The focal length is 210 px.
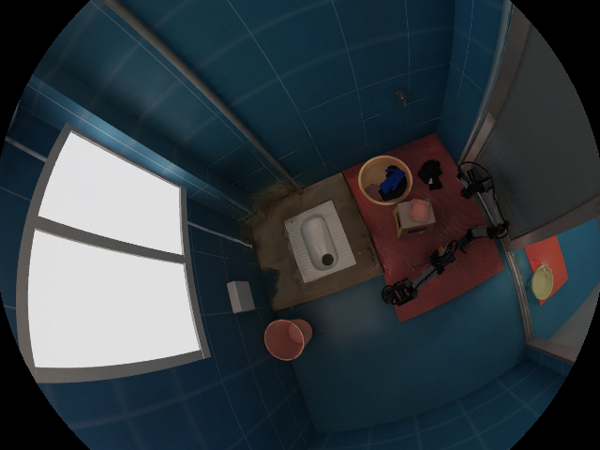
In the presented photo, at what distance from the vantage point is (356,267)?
1.333 m

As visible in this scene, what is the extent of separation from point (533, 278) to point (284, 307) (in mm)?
1850

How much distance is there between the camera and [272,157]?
1.160 metres

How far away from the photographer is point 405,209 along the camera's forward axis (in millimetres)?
1141

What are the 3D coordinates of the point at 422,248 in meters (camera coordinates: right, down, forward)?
(0.805, 0.157, 1.228)

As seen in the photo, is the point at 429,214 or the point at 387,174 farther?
the point at 387,174

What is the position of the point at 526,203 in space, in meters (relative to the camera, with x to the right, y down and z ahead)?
(1.212, -0.113, 0.661)

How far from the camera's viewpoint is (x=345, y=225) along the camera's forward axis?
4.707 feet

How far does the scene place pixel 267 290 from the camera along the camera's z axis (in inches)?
59.69

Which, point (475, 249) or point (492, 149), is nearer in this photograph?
point (492, 149)

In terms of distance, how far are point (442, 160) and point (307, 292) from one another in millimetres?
1394

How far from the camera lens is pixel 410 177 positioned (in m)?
1.254

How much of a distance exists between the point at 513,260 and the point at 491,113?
97.7 cm

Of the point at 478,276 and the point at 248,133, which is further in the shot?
the point at 478,276

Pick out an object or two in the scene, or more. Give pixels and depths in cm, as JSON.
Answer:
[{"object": "metal pipe", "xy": [183, 67], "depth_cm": 52.7}, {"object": "black cloth", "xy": [427, 176], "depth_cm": 131.1}, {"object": "white squat toilet", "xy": [308, 241], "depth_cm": 157.4}, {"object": "black garment", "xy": [389, 195], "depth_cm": 133.0}, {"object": "pale green bowl", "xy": [533, 278], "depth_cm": 76.9}, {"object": "folding stool", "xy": [403, 215], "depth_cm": 113.8}]

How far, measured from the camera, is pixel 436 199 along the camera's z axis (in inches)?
49.70

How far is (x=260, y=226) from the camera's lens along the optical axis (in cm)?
168.1

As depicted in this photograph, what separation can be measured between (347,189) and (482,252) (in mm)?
1089
